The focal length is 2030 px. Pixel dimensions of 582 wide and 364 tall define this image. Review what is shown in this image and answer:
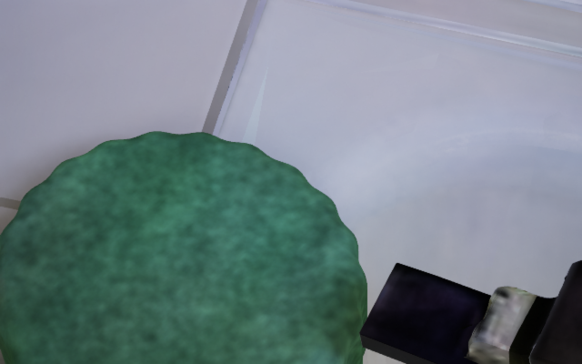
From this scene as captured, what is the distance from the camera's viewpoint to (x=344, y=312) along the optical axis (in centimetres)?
51.9

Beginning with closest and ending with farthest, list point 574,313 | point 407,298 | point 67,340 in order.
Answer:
point 574,313, point 407,298, point 67,340

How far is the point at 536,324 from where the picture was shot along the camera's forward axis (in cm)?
45.9

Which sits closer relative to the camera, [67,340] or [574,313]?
[574,313]

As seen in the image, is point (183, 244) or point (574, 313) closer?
point (574, 313)

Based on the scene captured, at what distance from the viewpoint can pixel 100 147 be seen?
0.550 m

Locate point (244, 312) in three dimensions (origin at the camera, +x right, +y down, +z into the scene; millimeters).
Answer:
(-12, 33, 519)

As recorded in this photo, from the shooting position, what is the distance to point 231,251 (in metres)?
0.530

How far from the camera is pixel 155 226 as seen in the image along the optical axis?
0.535 m

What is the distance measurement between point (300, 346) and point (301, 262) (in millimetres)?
25

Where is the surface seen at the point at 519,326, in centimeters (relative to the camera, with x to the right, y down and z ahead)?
(5.2, 3.3, 46.0)

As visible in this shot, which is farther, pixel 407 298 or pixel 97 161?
pixel 97 161

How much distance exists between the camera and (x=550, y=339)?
1.449 feet

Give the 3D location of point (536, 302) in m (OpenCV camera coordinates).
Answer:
(0.056, 0.027, 0.463)

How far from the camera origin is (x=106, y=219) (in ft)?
1.757

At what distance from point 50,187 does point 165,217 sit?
32 millimetres

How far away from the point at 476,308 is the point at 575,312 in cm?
3.9

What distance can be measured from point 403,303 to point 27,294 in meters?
0.104

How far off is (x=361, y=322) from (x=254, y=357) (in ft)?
0.099

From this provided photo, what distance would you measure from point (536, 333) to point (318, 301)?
80 millimetres

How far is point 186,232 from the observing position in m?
0.534

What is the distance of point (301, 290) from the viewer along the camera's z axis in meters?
0.522

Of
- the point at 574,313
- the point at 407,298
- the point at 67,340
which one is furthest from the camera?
the point at 67,340
